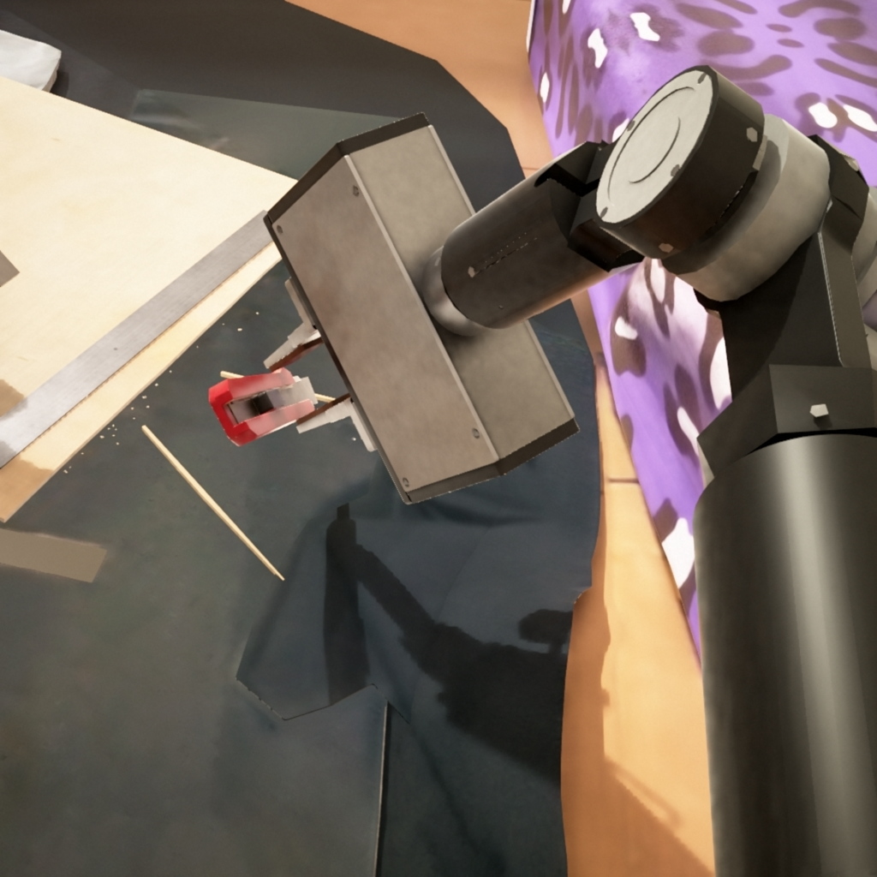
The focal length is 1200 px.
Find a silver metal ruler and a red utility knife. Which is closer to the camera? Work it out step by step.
Silver metal ruler: at (105, 354), depth ~ 74.3 cm
Red utility knife: at (247, 422), depth ~ 51.9 cm
Compare the depths: 51.9 < 74.3
Closer to the camera: red utility knife
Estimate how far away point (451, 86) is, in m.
1.144
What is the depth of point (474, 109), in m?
1.111
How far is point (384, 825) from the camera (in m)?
0.526
